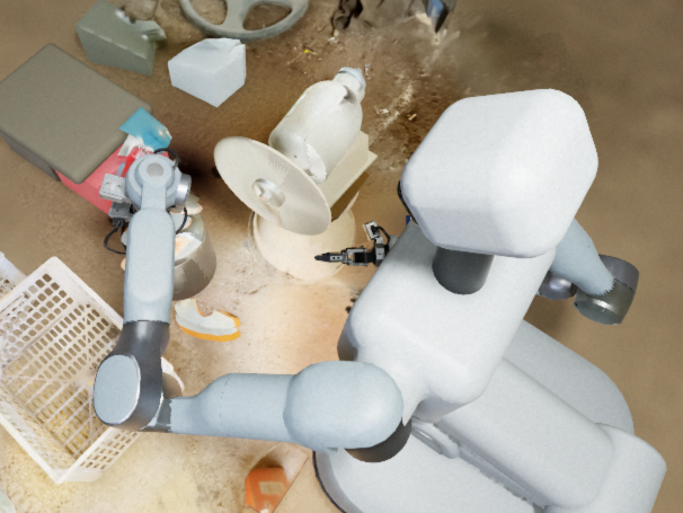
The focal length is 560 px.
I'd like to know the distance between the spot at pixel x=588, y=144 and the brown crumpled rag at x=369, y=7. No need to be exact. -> About 5 ft
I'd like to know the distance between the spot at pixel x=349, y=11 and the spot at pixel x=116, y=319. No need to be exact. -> About 4 ft
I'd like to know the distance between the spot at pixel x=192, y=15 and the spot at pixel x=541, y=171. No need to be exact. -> About 6 ft
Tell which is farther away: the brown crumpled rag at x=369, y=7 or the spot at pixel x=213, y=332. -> The brown crumpled rag at x=369, y=7
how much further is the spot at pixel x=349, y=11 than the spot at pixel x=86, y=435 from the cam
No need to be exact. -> About 2 ft
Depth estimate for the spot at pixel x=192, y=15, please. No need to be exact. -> About 6 ft
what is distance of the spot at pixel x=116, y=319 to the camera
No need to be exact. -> About 4 ft
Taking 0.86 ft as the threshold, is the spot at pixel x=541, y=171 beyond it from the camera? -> Yes
